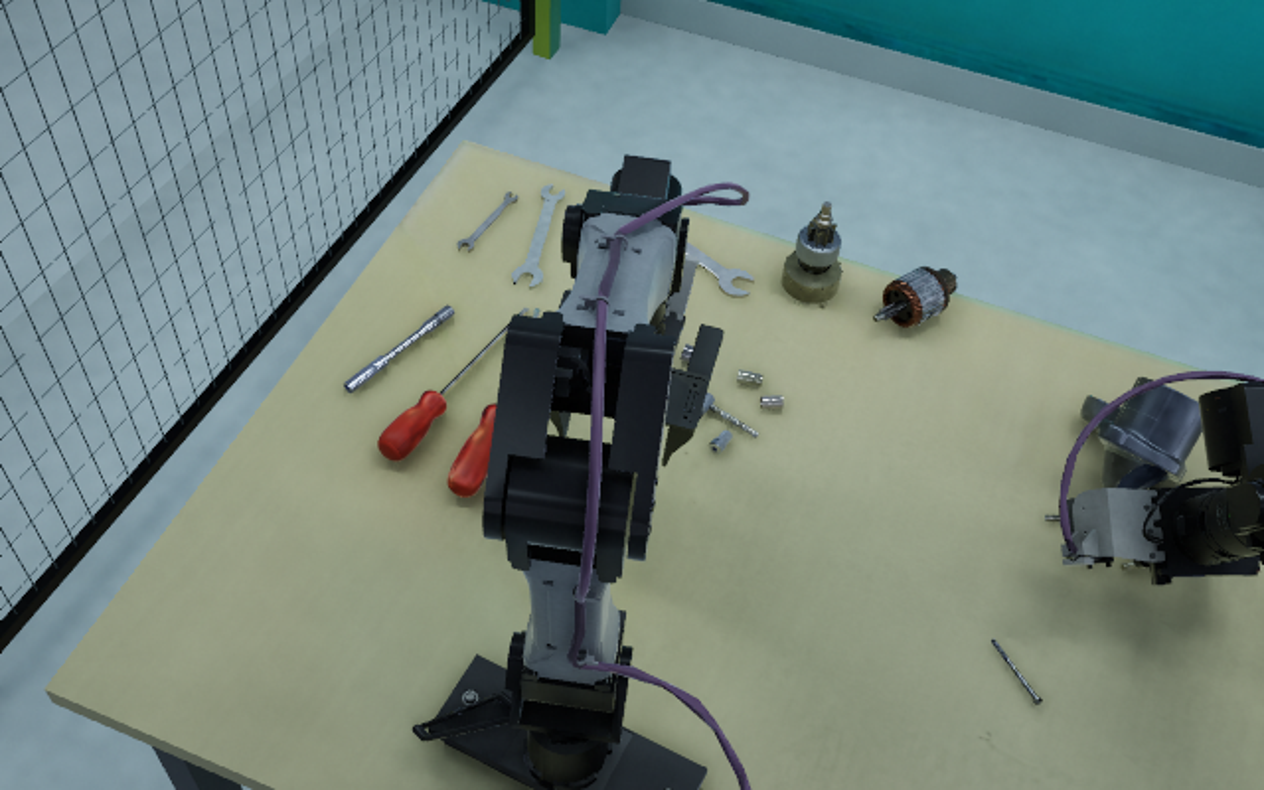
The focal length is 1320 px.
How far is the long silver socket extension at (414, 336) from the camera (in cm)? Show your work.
Physical span ≈ 13.8 cm
Opposite edges: (345, 389), (452, 308)
Span in pixels = √((452 − 345)² + (389 − 308)²) = 134 px
Distance from the camera = focal length × physical span / span in pixels = 1320 × 13.8 / 134 = 135.9 cm
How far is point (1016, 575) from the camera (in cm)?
117.9
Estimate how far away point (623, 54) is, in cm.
286.3
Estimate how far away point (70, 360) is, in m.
2.252
